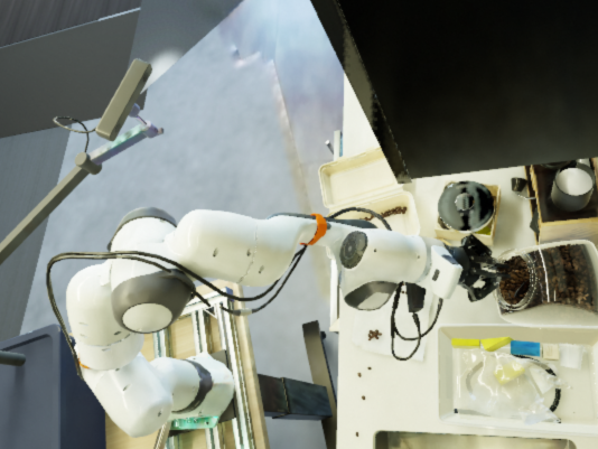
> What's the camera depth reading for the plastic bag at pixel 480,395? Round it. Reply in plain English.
The estimated depth of the plastic bag at pixel 480,395 from the camera is 105 cm.
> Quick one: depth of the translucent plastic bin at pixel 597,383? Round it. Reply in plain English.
The translucent plastic bin at pixel 597,383 is at a depth of 101 cm.
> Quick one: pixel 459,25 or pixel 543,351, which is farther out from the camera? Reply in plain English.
Of pixel 543,351 and pixel 459,25, the one farther from the camera is pixel 543,351.
